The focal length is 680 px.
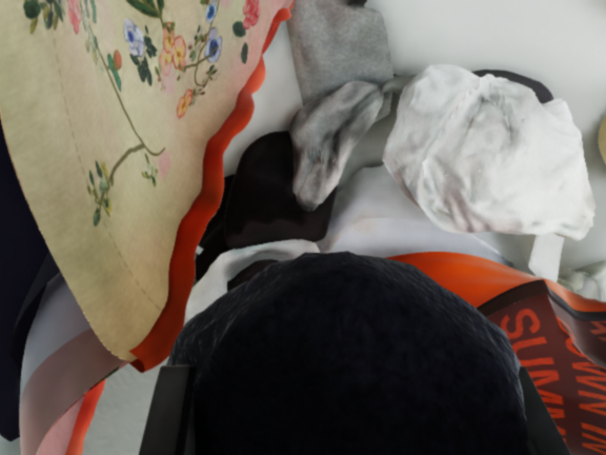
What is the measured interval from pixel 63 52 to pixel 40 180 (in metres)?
0.040

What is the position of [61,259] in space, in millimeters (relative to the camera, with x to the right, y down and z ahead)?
(-77, 10, 215)

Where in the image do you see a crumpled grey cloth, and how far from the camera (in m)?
(337, 118), 0.545 m

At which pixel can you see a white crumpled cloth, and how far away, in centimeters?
(455, 117), 46.3 centimeters

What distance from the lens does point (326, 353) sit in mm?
104

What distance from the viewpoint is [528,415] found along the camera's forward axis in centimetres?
11.5

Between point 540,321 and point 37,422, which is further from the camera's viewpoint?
point 540,321

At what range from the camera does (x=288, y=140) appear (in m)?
0.601

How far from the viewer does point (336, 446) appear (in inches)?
3.99

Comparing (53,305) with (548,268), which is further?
(548,268)

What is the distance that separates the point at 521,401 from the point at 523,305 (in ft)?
1.189

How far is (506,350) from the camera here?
0.405 feet

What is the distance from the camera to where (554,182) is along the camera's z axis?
0.441 m

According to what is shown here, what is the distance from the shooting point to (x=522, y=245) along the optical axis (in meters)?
0.555

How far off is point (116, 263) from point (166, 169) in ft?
0.233

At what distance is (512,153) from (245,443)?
1.227 ft

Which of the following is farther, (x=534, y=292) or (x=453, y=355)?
(x=534, y=292)

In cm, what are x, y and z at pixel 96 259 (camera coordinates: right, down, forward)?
(-6.9, 1.1, 22.6)

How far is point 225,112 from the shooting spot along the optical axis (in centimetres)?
36.1
